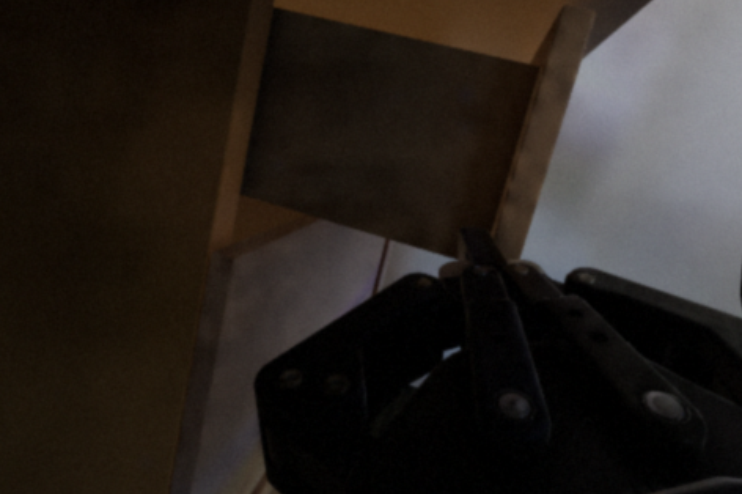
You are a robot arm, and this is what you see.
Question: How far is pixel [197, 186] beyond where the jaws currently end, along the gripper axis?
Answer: 1.4 inches or so.

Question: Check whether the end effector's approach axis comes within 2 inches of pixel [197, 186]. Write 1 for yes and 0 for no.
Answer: 0

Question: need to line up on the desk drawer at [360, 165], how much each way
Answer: 1.9 inches to the left and 1.0 inches up.

